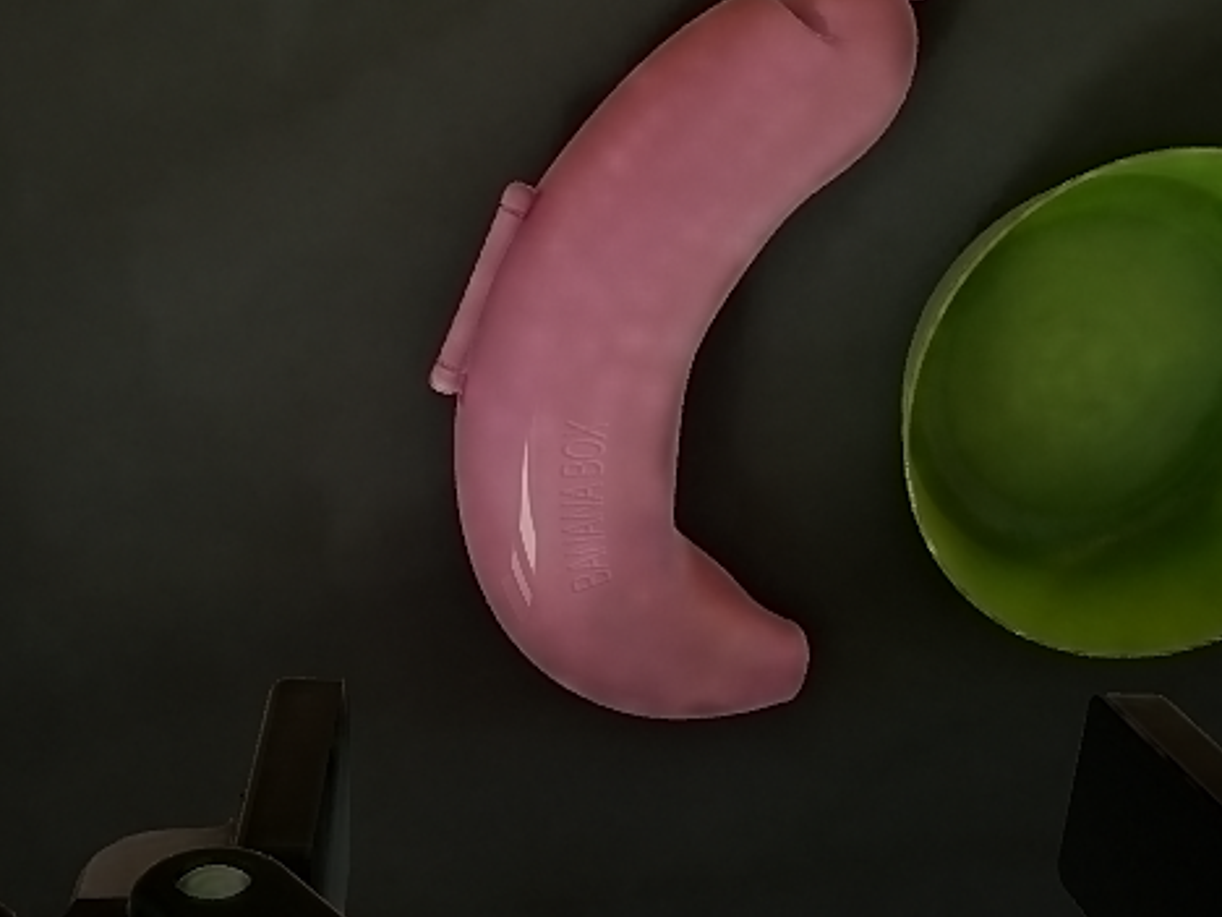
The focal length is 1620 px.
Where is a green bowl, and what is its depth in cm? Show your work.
Position in the image: (1061, 408)
Edges: (1163, 149), (1163, 655)
Size in the image = 655 − 149 = 506 px
True size ≈ 12.1 cm
Distance = focal length × true size ÷ size in the image = 1620 × 12.1 ÷ 506 = 38.7 cm
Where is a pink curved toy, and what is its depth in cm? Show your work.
Position in the image: (654, 273)
Edges: (586, 697), (713, 5)
Size in the image = √((713 − 586)² + (697 − 5)²) = 704 px
True size ≈ 16.4 cm
Distance = focal length × true size ÷ size in the image = 1620 × 16.4 ÷ 704 = 37.7 cm
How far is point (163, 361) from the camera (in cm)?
41.5
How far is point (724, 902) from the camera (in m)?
0.476
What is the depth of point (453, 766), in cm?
45.9
